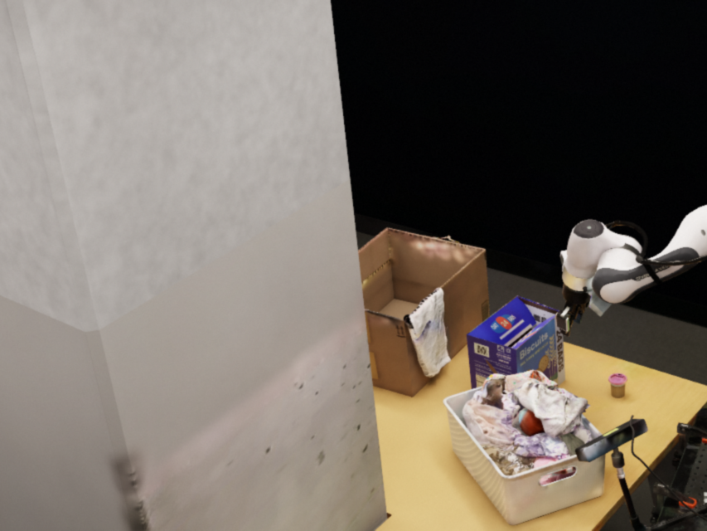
| the white crumpled cloth @ (536, 397) z distance from camera | 10.2 ft |
| the point at (78, 377) z distance from camera | 7.6 ft |
| the point at (186, 21) z distance from camera | 7.2 ft |
| the white hand towel @ (433, 354) z distance from camera | 11.7 ft |
| the white plastic bin @ (538, 501) z distance from camera | 10.0 ft |
| the point at (138, 213) z distance from camera | 7.3 ft |
| deeper of the point at (668, 51) and the point at (198, 366) | The point at (668, 51) |
| camera-to-point at (165, 255) distance | 7.5 ft |
